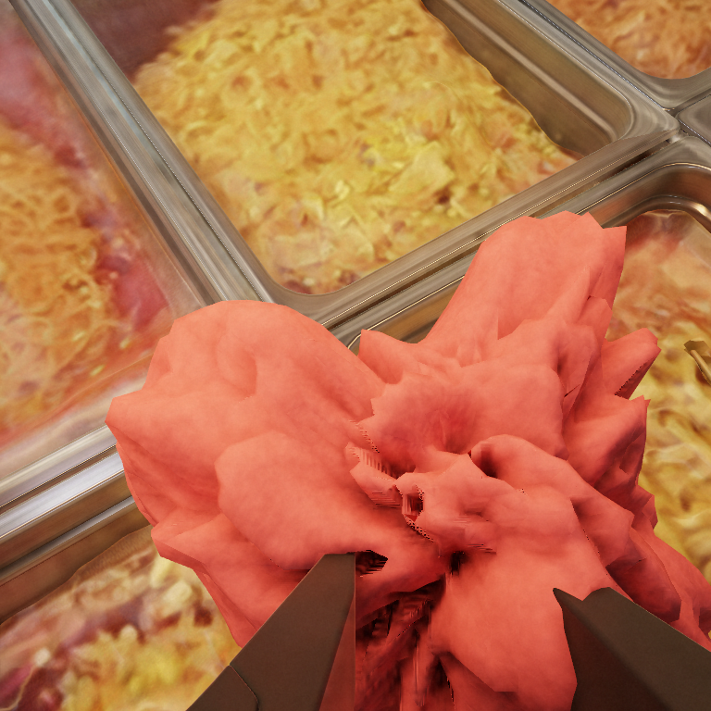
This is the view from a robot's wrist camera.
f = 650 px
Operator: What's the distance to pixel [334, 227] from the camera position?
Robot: 471 mm.
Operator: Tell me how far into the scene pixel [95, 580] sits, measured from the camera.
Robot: 367 mm.
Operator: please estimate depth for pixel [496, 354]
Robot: 116 mm.
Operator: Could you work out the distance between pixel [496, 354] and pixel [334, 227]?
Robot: 369 mm.
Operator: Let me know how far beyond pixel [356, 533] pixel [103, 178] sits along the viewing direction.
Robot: 409 mm.
